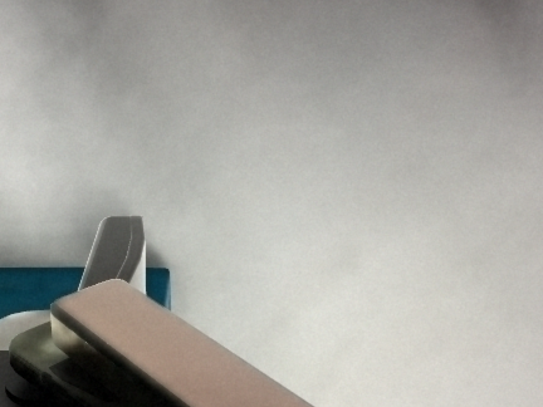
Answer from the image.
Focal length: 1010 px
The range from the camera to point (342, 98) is 25.0 cm.
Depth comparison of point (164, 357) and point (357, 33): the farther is point (357, 33).
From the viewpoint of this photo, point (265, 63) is 24.6 cm away.
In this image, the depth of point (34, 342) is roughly 11.4 cm.
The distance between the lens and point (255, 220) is 26.1 cm.
